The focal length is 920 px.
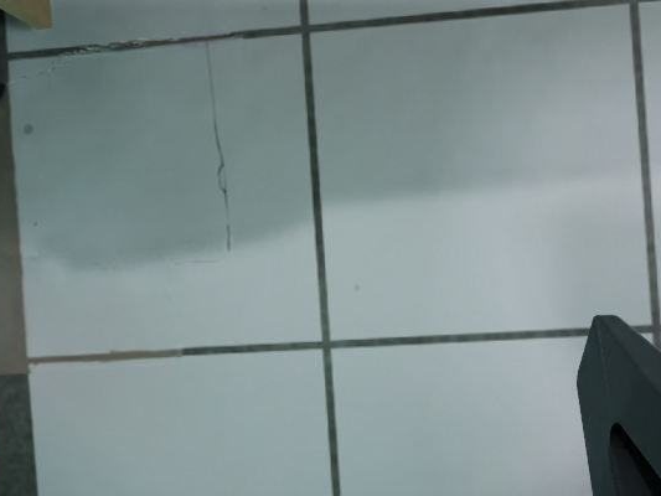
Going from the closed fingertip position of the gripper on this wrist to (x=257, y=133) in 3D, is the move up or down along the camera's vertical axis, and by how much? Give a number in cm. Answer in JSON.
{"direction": "up", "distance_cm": 12.0}

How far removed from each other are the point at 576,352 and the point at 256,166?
33.3cm

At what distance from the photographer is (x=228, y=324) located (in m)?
0.851

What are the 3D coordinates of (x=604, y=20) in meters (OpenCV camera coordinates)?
(0.242, -0.201, 0.819)

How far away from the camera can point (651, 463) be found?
10.8cm

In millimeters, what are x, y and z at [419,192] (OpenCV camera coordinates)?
(81, -50, 834)

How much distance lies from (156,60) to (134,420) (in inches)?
13.37

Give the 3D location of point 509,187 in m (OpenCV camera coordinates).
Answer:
(0.159, -0.054, 0.826)

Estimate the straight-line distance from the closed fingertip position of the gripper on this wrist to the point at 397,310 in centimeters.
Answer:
71.0

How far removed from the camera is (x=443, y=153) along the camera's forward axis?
0.832 metres

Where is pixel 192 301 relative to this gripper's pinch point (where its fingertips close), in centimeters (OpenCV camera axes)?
(-12.0, 3.7, 72.4)

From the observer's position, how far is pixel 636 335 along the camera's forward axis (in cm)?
11.9

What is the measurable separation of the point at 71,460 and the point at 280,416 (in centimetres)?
20.6

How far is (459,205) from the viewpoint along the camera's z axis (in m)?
0.831

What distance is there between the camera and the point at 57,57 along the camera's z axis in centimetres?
86.7

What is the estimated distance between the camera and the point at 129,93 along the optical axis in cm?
86.0

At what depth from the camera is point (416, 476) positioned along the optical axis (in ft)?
2.738

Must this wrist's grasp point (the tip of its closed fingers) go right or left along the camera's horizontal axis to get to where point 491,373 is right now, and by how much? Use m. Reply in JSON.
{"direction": "right", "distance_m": 0.153}

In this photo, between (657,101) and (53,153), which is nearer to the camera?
(657,101)

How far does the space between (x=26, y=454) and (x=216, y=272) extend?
25.4cm

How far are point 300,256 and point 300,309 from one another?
49 millimetres

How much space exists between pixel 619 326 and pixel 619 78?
2.446ft

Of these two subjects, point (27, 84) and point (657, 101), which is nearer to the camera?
point (657, 101)

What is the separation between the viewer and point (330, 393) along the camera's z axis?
33.14 inches
